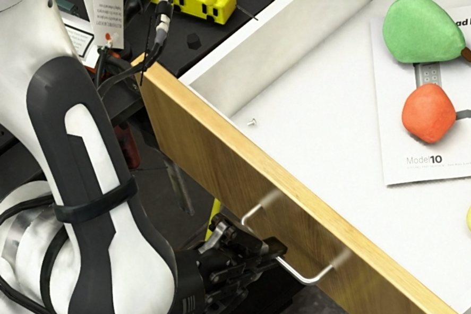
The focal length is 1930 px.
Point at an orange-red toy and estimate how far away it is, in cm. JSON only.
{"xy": [429, 111], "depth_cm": 189.3}
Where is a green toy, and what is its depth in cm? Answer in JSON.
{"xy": [403, 20], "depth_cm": 194.7}
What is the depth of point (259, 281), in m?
2.63
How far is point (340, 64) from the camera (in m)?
2.01
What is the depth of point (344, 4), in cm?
200.9
